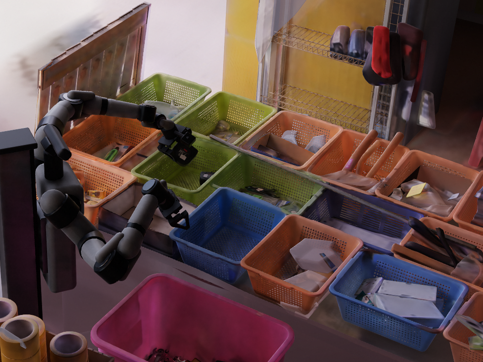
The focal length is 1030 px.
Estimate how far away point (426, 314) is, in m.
3.132
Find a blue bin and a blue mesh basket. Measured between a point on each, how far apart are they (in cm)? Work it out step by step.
Blue bin: pixel (451, 308), depth ≈ 324.2 cm
Blue mesh basket: pixel (221, 195), depth ≈ 362.9 cm
Gap in the image plane ≈ 78.8 cm
Depth gap = 362.9 - 324.2 = 38.7 cm
Distance = √(gap in the image plane² + depth gap²) = √(78.8² + 38.7²) = 87.8 cm
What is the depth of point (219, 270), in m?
3.363
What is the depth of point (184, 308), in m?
3.381
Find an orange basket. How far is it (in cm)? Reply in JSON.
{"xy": [293, 228], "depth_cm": 351.8}
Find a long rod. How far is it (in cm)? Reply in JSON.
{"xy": [245, 152], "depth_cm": 384.0}
